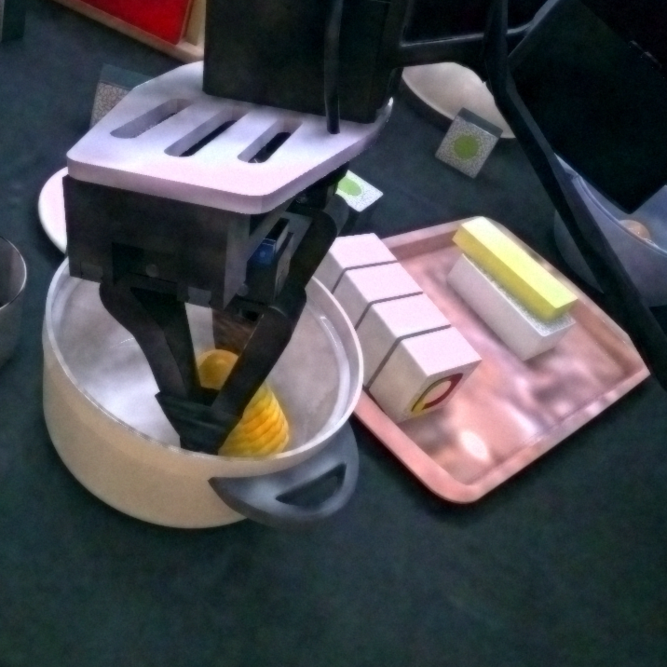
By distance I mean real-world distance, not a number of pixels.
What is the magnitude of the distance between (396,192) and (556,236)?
119mm

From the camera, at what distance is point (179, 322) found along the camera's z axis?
0.655ft

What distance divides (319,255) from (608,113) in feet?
0.361

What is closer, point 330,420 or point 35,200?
point 330,420

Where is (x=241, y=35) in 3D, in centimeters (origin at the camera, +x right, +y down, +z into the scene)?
(-2.3, -7.4, 17.1)

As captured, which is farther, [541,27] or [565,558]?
[565,558]

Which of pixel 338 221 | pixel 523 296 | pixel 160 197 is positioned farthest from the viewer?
pixel 523 296

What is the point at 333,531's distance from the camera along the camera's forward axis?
0.272 meters

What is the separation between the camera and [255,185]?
0.132 metres

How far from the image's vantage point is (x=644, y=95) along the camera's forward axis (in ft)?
0.494

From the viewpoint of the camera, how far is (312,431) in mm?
273

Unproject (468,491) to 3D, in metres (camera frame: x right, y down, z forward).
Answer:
(0.057, 0.068, 0.300)

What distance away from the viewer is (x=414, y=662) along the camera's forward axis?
0.248 m

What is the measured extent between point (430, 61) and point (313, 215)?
0.079 metres

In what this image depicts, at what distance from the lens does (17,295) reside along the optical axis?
24.7 centimetres

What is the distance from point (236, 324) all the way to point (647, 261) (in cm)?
30.5

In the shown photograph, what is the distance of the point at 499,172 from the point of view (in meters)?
0.575

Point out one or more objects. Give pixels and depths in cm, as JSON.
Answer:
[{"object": "yellow block", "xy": [526, 285], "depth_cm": 39.2}]
